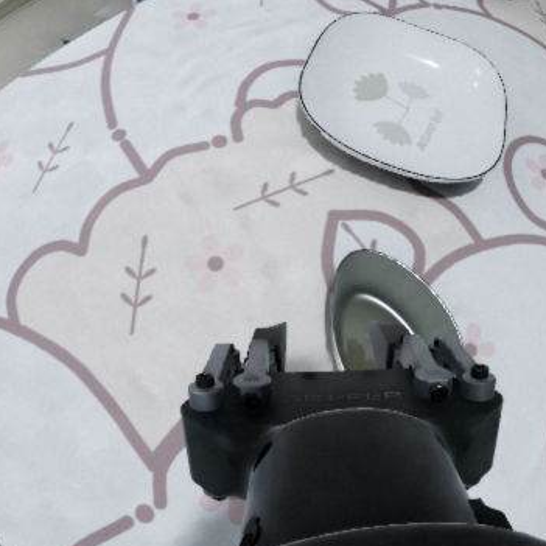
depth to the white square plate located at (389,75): 40 centimetres
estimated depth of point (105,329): 31 centimetres
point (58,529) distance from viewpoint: 26 centimetres
